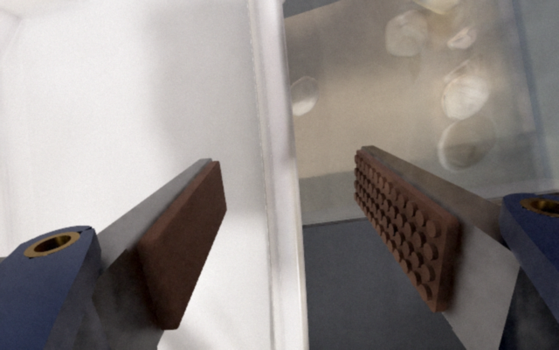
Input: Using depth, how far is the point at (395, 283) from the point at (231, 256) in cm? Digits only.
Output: 12.2
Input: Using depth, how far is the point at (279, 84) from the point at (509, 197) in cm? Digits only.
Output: 10.5
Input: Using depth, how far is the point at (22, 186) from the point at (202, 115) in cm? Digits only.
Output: 18.6
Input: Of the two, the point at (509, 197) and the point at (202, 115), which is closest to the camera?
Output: point at (509, 197)
